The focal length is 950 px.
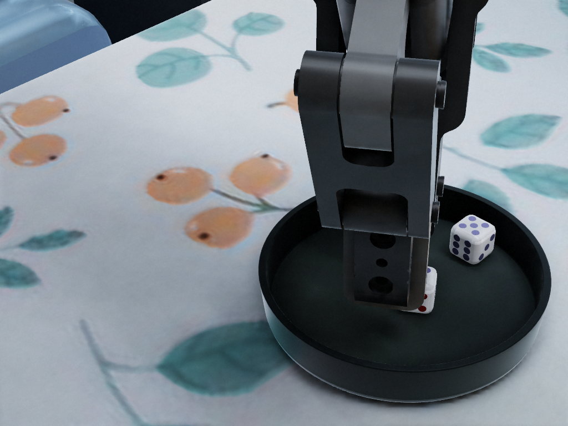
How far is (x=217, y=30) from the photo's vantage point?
0.42 metres

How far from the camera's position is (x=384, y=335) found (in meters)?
0.27

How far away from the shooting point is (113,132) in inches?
14.30

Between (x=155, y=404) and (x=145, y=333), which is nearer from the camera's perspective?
(x=155, y=404)

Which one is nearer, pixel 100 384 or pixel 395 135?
pixel 395 135

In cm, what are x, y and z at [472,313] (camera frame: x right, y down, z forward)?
(5.5, 2.9, 27.8)

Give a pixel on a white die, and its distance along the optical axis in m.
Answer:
[472, 229], 0.290 m

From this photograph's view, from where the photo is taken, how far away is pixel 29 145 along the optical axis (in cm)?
35.7

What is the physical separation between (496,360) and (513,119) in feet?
0.46

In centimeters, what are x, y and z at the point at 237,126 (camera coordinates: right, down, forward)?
(-1.8, -3.3, 36.5)

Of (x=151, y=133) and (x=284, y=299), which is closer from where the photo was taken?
(x=284, y=299)

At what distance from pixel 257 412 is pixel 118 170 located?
12.4 cm

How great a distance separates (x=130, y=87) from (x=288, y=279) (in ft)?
0.45

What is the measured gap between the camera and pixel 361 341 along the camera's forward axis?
27.0 cm

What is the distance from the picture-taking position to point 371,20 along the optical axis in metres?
0.17

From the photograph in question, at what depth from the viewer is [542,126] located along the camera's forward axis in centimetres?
36.1

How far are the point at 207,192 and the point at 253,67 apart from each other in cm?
8.6

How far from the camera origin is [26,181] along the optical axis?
0.34 meters
